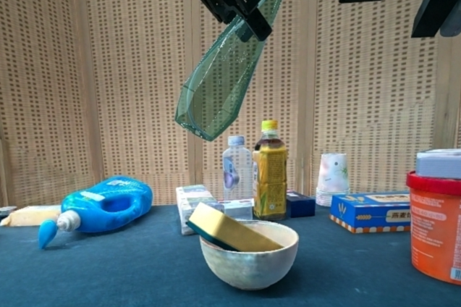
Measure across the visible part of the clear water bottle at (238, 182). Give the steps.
Real span ≈ 5.3 cm
Edges: (223, 182), (250, 182)
Apparent span = 250 - 223 = 27 px
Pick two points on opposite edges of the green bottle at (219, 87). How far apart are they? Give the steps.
Real span ≈ 16.1 cm
Edges: (188, 130), (256, 37)
Apparent span = sqrt((256 - 188)^2 + (130 - 37)^2) = 115 px
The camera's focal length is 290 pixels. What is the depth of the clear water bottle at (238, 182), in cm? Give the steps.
Distance from the camera = focal length * real span / apparent span = 290 * 5.3 / 27 = 56.9 cm
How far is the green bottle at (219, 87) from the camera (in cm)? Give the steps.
Distance from the camera = focal length * real span / apparent span = 290 * 16.1 / 115 = 40.6 cm
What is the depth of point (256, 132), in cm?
126.9
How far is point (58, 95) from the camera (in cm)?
123.0
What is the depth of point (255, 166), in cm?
60.5
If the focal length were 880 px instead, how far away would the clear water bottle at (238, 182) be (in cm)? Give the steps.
Distance from the camera = focal length * real span / apparent span = 880 * 5.3 / 27 = 172.7 cm
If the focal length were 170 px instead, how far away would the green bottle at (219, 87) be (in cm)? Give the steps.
Distance from the camera = focal length * real span / apparent span = 170 * 16.1 / 115 = 23.8 cm
